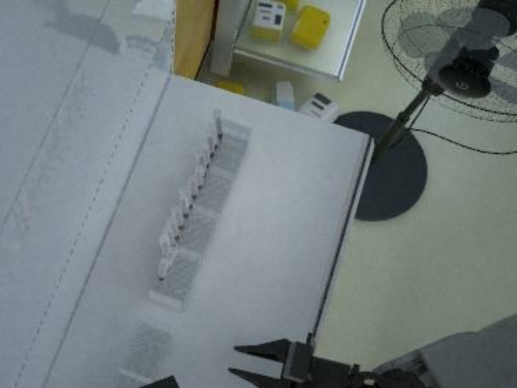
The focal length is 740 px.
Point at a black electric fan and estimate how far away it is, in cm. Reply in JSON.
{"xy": [402, 180], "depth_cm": 243.7}
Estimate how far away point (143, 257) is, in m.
1.146
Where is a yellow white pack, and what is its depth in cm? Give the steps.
Pixel: (271, 21)
Opposite edges: (251, 18), (283, 23)
Size in the image = sqrt((283 - 251)**2 + (23 - 18)**2) = 32 px
Real size ~ 10.1 cm
Distance from the camera = focal length * real size / size in the image = 740 * 10.1 / 32 = 233.6 cm
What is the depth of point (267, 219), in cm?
117.3
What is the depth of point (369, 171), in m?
2.430
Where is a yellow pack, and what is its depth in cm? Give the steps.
Pixel: (316, 26)
Opposite edges: (301, 45), (319, 9)
Size in the image = sqrt((319 - 301)**2 + (45 - 9)**2) = 40 px
Real size ~ 13.0 cm
Distance from the camera = focal length * real size / size in the image = 740 * 13.0 / 40 = 240.5 cm
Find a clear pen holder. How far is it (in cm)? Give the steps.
Pixel: (237, 147)
Opposite edges: (163, 303), (237, 123)
Size in the image = sqrt((237 - 163)**2 + (303 - 123)**2) = 195 px
Real size ~ 30.7 cm
Distance from the camera = focal length * real size / size in the image = 740 * 30.7 / 195 = 116.5 cm
